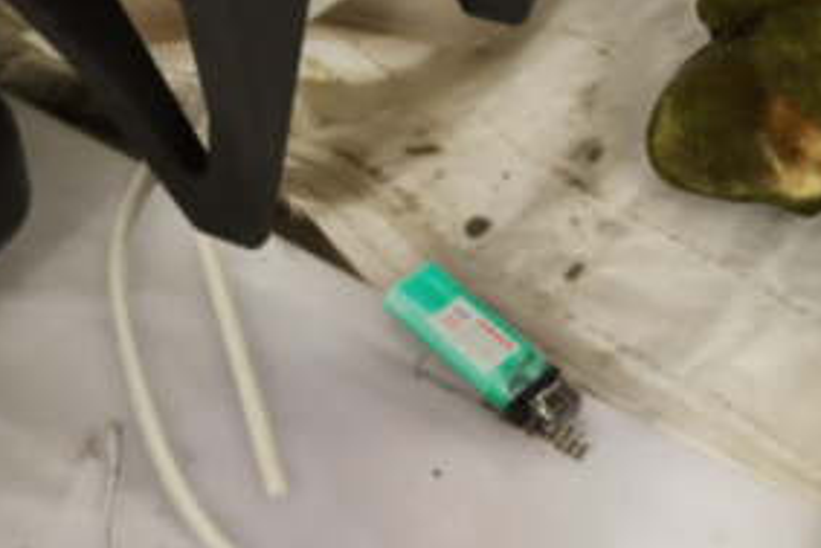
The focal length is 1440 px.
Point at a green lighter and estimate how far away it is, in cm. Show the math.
Location: (477, 358)
Endpoints: (403, 279), (566, 423)
Size in pixels = √((566 - 403)² + (423 - 279)²) = 217 px
Real size ≈ 8.1 cm
Depth = focal length · real size / size in pixels = 1440 · 8.1 / 217 = 53.8 cm
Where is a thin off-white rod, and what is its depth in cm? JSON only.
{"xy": [271, 456], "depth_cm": 47.4}
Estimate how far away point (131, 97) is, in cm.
22.3
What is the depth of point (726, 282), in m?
0.548
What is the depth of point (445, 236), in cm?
55.0
